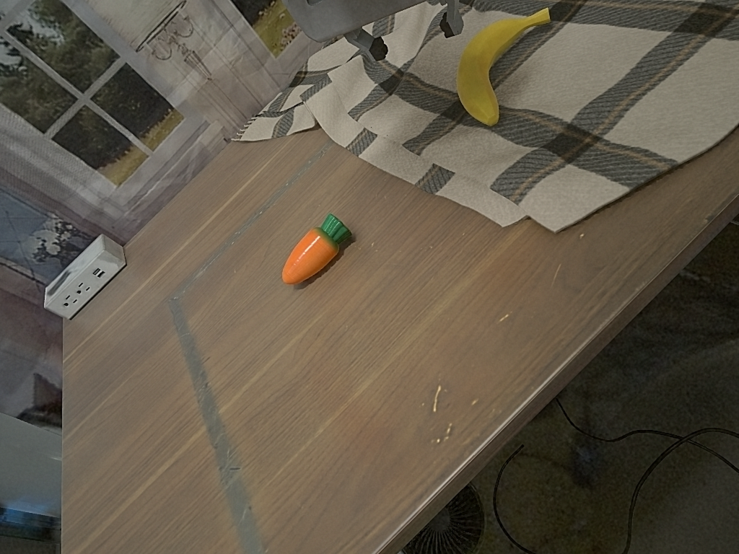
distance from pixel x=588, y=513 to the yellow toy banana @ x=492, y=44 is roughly 38.1 inches
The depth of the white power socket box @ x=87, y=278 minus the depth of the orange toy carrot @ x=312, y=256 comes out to 11.2 inches.
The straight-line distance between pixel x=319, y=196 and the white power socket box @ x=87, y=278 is 18.0 inches.
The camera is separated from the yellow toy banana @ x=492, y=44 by 20.8 inches.
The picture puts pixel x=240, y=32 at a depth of 31.2 inches.
